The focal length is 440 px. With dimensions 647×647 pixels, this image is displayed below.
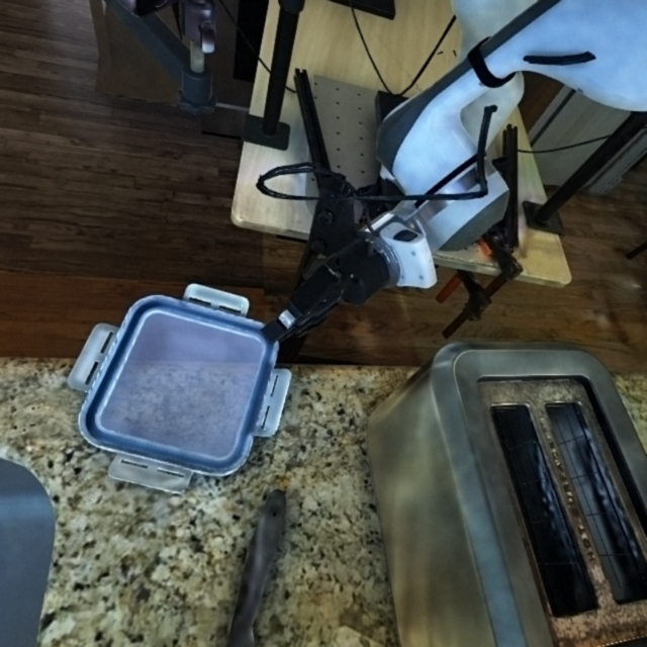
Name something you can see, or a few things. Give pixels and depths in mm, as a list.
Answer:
- dark serving spoon (263, 559): 414 mm
- clear lid (220, 364): 492 mm

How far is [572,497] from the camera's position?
1.109 feet

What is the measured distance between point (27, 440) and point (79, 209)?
1.460m

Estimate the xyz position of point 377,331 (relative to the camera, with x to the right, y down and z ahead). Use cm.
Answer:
(21.0, 2.9, 171.0)

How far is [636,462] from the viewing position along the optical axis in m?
0.358

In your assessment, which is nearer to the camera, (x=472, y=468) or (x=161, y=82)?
(x=472, y=468)

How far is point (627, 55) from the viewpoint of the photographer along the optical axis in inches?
12.77

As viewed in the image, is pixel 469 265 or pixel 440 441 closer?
pixel 440 441

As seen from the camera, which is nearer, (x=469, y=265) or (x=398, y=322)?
(x=469, y=265)

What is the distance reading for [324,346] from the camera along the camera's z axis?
5.305 feet

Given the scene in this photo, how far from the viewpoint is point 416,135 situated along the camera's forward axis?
489mm

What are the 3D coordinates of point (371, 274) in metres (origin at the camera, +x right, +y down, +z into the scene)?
(0.058, -0.060, 0.535)

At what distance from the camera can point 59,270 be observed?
1.501m

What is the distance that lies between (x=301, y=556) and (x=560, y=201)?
2.710ft

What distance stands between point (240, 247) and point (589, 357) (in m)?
1.494

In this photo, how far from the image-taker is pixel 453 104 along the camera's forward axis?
17.94 inches

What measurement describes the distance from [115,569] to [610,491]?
17.07 inches

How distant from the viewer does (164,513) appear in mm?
429
